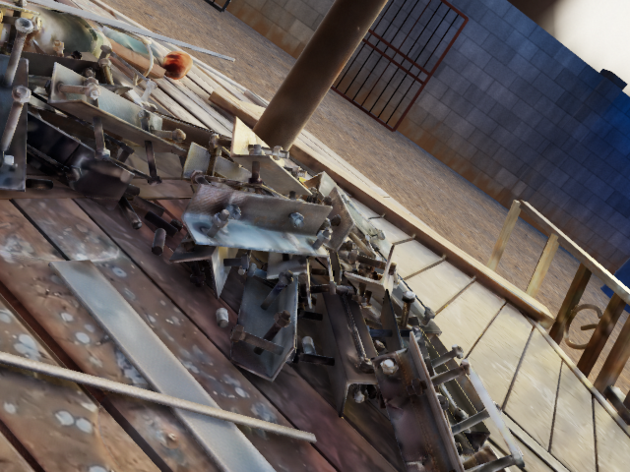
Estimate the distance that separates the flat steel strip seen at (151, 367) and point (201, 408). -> About 4.7 cm.
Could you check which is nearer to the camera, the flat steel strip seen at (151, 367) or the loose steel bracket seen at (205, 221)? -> The flat steel strip.
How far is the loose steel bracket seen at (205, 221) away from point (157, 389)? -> About 20.1 cm.
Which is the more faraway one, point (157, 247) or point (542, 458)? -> Point (542, 458).
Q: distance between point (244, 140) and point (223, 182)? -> About 5.1 cm.
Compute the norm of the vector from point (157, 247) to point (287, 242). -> About 13.0 cm.
